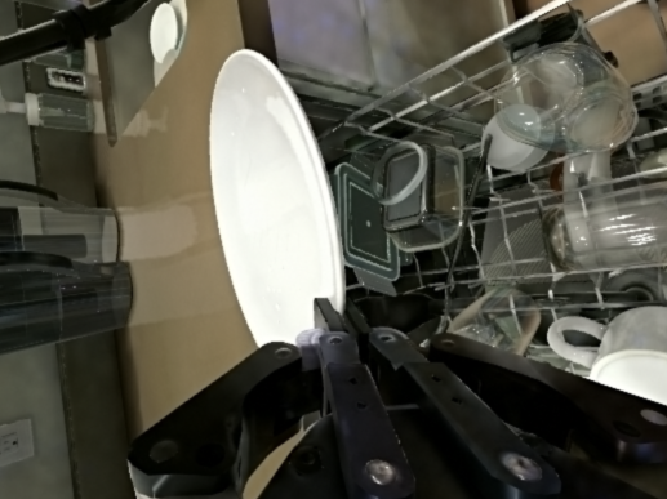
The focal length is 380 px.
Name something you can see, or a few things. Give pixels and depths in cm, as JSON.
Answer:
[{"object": "dishwasher rack", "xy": [583, 165], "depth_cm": 49.3}, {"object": "glass food box", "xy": [445, 173], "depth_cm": 51.6}, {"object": "black water pitcher", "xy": [1, 307], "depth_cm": 47.4}, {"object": "white plate", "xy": [275, 137], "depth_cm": 19.9}]

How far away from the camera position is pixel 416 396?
0.10 meters

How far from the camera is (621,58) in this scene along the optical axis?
93.3 cm

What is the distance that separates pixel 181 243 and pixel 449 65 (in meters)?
0.36

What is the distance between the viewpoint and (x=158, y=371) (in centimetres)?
57.0

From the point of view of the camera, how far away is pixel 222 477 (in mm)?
73

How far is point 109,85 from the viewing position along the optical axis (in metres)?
0.68

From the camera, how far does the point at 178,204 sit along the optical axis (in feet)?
1.52

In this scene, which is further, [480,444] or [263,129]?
[263,129]

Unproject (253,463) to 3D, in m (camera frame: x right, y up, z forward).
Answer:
(-0.024, -0.060, 0.102)

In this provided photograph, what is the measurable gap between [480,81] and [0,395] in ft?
3.54

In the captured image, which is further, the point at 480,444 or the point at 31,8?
the point at 31,8

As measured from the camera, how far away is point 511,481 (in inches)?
2.84

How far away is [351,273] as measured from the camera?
1299mm

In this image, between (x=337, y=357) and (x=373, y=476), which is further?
(x=337, y=357)

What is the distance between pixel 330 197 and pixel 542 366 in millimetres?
84

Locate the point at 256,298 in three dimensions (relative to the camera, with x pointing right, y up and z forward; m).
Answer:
(-0.065, -0.039, 0.287)

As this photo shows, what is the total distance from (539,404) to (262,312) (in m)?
0.20
